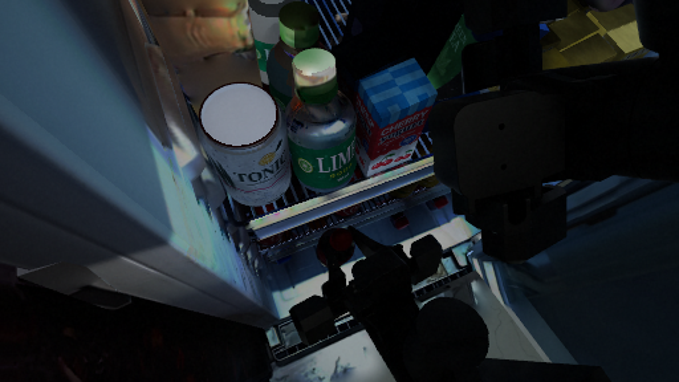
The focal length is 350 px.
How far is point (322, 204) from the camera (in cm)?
31.7
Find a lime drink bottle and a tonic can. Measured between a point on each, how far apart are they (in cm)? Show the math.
Lime drink bottle: at (320, 169), depth ≈ 28.5 cm
Tonic can: at (248, 135), depth ≈ 23.4 cm
Offset across the image ≈ 4.8 cm
Depth offset = 28.5 − 23.4 = 5.1 cm
Total distance = √(offset across the image² + depth offset²) = √(4.8² + 5.1²) = 7.0 cm
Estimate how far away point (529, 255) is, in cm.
23.2
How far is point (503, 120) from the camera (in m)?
0.17
